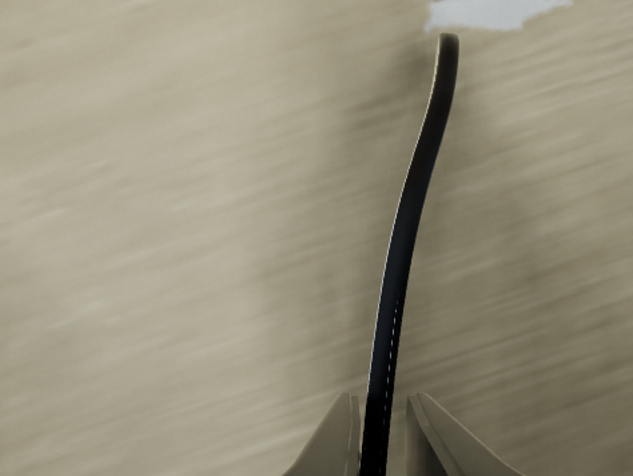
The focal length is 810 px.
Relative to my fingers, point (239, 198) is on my left.
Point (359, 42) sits 0.069 m from the gripper's fingertips.
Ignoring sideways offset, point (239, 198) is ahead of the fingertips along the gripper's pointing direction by 0.046 m.
